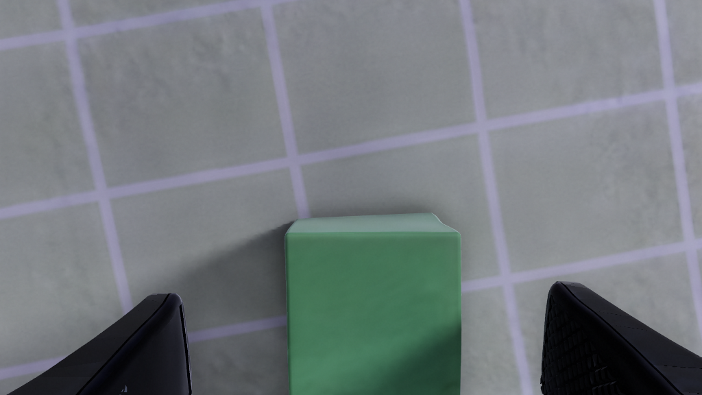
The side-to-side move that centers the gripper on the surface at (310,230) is 1 cm left.
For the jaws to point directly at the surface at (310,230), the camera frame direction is up.
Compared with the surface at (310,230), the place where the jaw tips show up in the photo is lower.
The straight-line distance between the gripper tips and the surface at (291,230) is 2 cm.
